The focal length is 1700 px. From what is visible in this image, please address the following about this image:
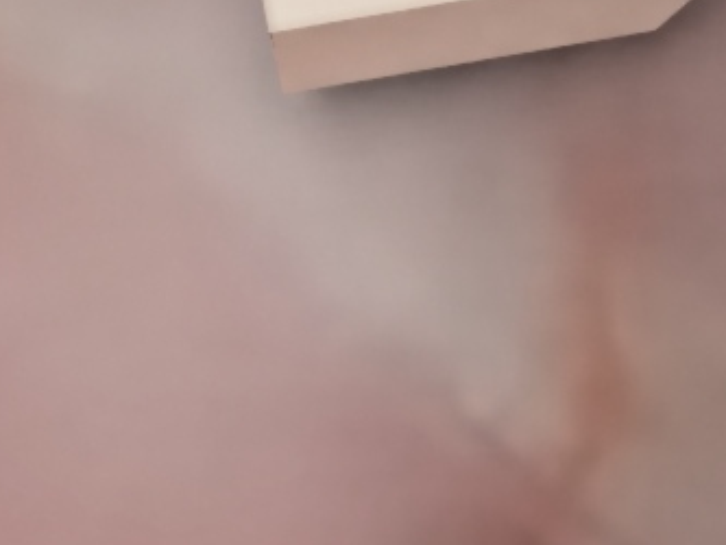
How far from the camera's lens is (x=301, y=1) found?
0.14 m

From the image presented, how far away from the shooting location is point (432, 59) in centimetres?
17.6

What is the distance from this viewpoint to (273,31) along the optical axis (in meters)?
0.14

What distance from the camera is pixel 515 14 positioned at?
15.6 cm

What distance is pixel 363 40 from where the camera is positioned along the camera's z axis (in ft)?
0.51

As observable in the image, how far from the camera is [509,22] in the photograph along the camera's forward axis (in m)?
0.16

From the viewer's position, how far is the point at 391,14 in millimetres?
145
